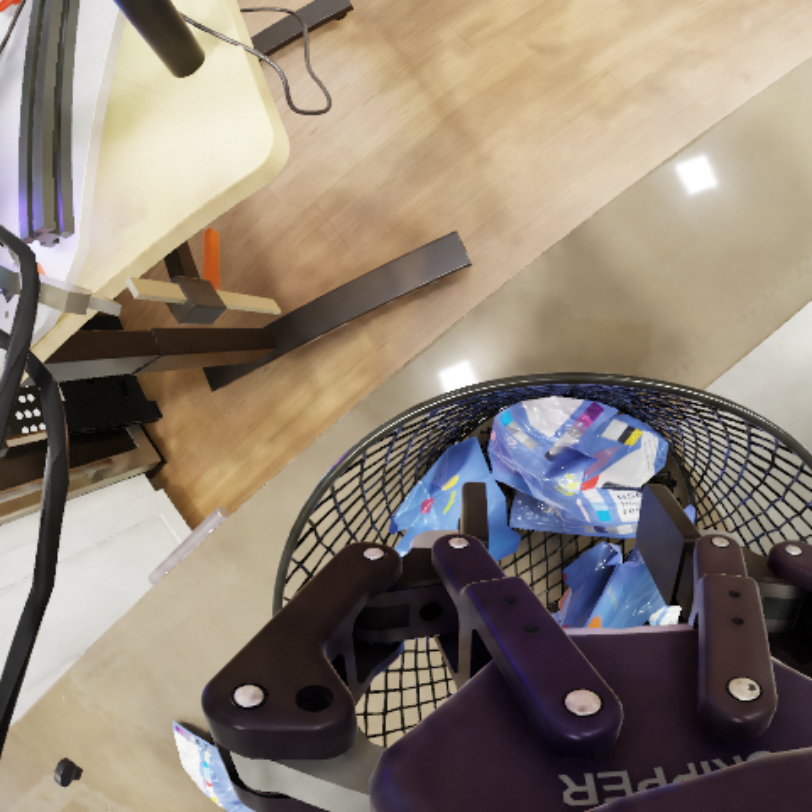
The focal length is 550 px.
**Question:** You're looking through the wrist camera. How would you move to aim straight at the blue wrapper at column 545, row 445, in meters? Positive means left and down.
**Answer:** (0.002, -0.011)

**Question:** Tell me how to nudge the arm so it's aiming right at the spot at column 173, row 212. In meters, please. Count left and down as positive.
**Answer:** (0.225, -0.118)

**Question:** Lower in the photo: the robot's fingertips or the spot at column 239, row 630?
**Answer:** the spot at column 239, row 630

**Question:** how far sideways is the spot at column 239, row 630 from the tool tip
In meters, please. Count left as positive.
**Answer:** 0.167

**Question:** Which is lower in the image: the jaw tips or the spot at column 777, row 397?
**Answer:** the jaw tips

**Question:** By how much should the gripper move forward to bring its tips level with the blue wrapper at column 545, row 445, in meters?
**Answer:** 0.030

